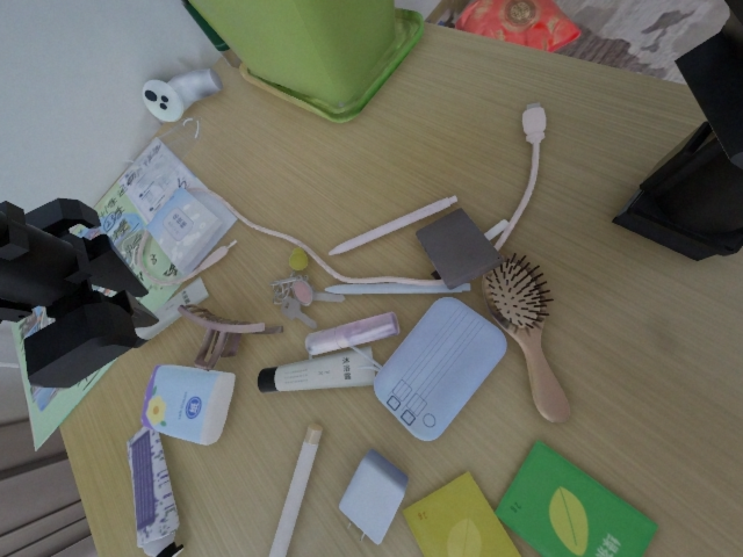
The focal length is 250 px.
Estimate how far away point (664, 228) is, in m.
0.183
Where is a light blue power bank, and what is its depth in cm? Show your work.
Location: (432, 402)
Edge pixels: (382, 403), (474, 311)
Size in pixels = sqrt((474 - 382)^2 + (403 - 311)^2) = 130 px
True size ≈ 10.8 cm
Depth = focal length * true size / size in pixels = 250 * 10.8 / 130 = 20.8 cm
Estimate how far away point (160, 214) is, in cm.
36.7
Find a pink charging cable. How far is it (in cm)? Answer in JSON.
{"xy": [535, 125], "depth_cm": 24.6}
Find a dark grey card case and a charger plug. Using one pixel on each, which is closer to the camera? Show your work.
Dark grey card case: at (464, 243), depth ≈ 22.7 cm
Charger plug: at (379, 489), depth ≈ 19.2 cm
Compare the depths: 19.2 < 22.7
Answer: charger plug
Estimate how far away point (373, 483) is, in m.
0.194
